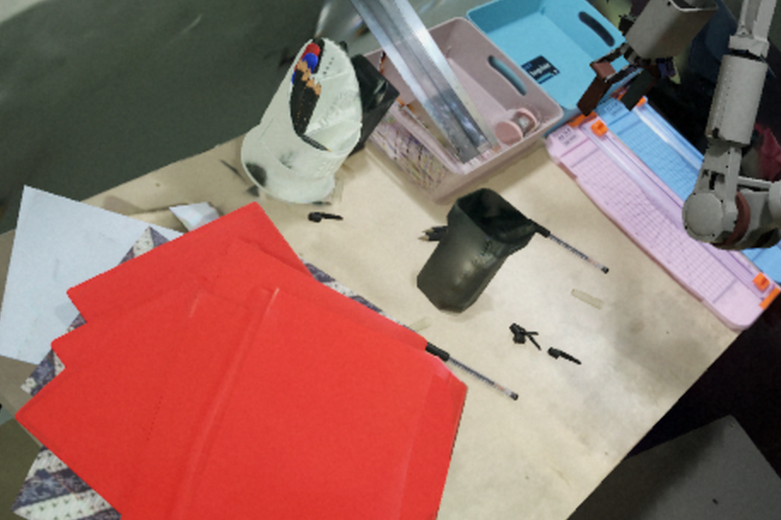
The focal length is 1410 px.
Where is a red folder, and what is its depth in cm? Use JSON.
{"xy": [168, 450], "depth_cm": 133.2}
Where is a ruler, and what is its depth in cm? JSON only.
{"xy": [467, 118], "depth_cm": 199.8}
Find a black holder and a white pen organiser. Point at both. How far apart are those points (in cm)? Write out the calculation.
Black holder: at (487, 233), depth ≈ 174.1 cm
White pen organiser: at (270, 144), depth ≈ 170.2 cm
Gap across the image ≈ 28.3 cm
Depth gap = 174.1 - 170.2 = 3.9 cm
Straight-line distance = sqrt(gap across the image^2 + depth gap^2) = sqrt(28.3^2 + 3.9^2) = 28.6 cm
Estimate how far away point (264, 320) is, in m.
1.457
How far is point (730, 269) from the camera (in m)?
2.101
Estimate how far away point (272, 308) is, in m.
1.469
